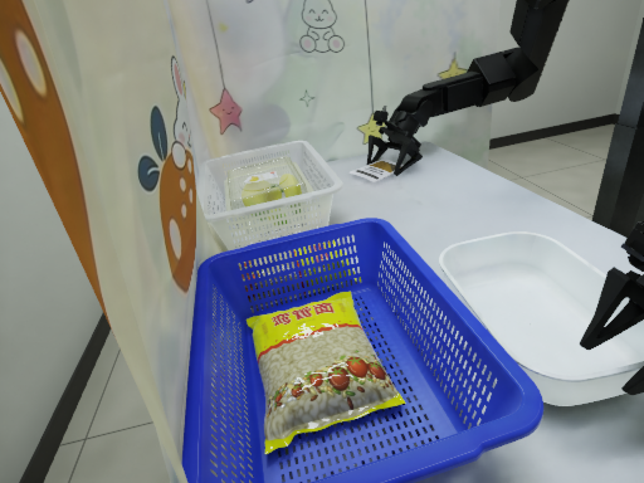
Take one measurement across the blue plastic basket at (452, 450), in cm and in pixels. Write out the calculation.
Physical span ≈ 28.7 cm
Opposite edges: (190, 350), (505, 350)
Span in pixels = 505 - 190 = 315 px
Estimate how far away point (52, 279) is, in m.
1.46
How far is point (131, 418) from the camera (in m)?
1.34
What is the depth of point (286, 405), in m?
0.38
